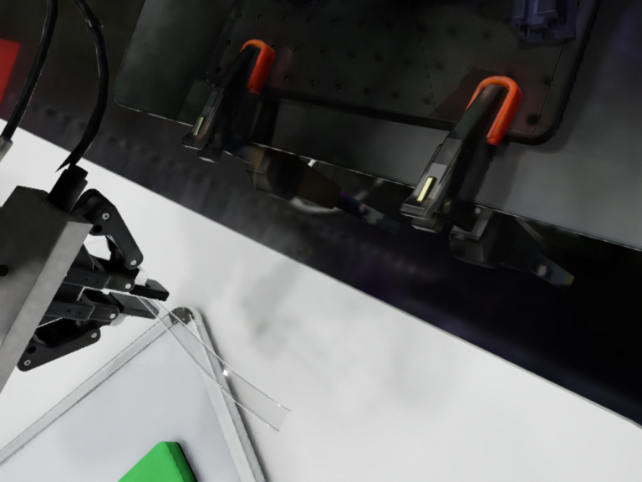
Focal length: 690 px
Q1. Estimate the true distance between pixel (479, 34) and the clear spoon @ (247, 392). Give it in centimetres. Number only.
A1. 28.5

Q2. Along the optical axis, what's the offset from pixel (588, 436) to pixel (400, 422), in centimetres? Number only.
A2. 6.5

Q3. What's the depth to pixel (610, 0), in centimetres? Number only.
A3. 43.2

